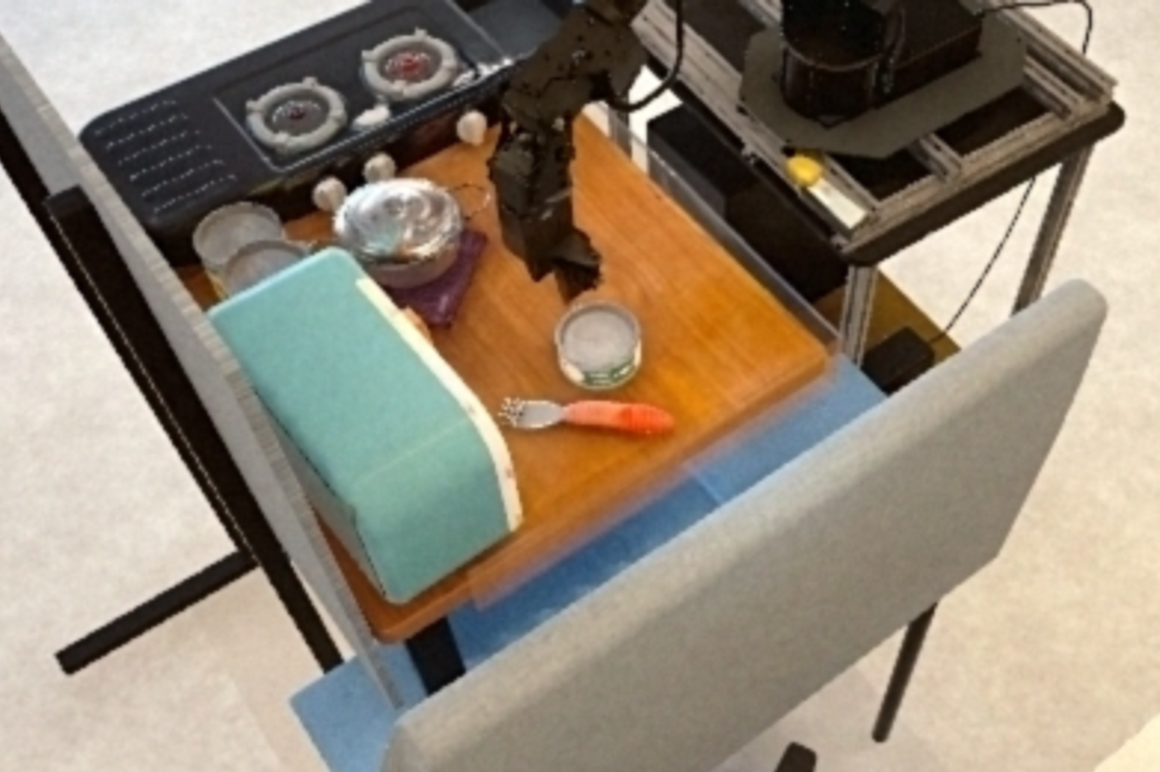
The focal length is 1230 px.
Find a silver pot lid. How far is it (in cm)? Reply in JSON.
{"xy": [384, 236], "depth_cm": 98.1}
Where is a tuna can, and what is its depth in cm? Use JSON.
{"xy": [609, 360], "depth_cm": 95.7}
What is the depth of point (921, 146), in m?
1.15
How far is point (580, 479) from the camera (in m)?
0.92
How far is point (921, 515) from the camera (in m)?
0.93
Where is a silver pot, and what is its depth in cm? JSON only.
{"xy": [375, 271], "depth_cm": 99.7}
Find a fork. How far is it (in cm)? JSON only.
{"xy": [639, 414], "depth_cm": 93.4}
